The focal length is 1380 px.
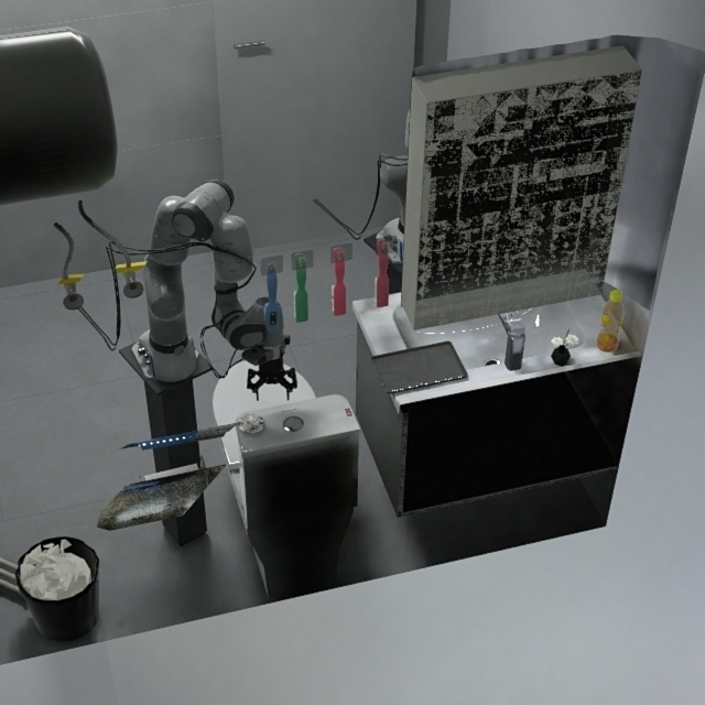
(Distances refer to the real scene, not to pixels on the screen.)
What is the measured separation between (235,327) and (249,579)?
114.7 centimetres

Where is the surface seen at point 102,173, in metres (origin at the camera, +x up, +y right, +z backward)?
(0.431, -0.601, -3.328)

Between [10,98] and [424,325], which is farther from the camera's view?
[424,325]

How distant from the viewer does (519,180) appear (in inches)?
145.15

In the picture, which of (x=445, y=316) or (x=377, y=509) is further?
(x=377, y=509)

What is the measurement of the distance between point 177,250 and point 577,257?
1.186 m

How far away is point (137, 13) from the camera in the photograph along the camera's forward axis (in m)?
5.123

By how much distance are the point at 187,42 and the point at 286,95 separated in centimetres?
47.0

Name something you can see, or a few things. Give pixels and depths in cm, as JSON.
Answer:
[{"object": "chrome tap", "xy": [513, 364], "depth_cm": 426.9}, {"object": "angular folded holder", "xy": [149, 506], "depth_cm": 415.3}, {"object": "black waste bin", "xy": [72, 615], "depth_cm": 440.8}, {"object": "toilet", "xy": [288, 494], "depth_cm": 430.7}, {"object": "dark grey tray", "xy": [412, 370], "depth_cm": 427.8}, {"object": "pink scrub brush", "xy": [340, 292], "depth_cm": 379.0}]

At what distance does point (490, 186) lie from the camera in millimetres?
3838

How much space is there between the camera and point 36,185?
129.39 inches

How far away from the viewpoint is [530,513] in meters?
4.943

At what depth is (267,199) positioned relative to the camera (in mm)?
5842

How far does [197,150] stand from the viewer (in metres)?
5.609

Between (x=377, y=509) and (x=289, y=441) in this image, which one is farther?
(x=377, y=509)

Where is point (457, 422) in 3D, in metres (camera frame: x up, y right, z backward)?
(-0.244, 0.367, -4.817)

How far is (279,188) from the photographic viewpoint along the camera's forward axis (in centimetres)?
582.1

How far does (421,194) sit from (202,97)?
6.765 feet
